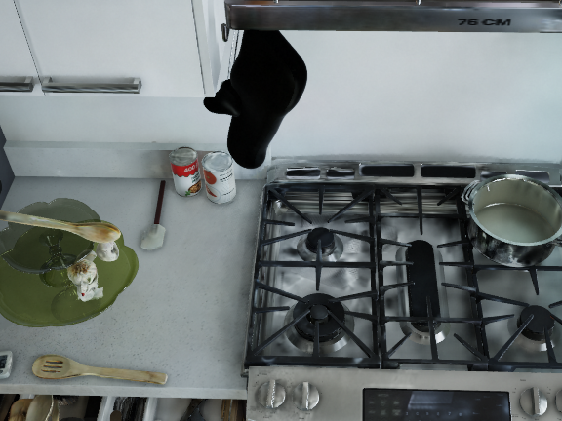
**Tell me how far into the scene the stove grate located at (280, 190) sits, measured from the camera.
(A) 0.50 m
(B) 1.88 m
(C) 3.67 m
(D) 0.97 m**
(B) 1.88 m

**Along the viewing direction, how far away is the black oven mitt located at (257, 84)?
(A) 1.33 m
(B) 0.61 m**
(A) 1.33 m

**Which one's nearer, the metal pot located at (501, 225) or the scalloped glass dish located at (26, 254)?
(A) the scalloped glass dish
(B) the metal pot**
(A) the scalloped glass dish

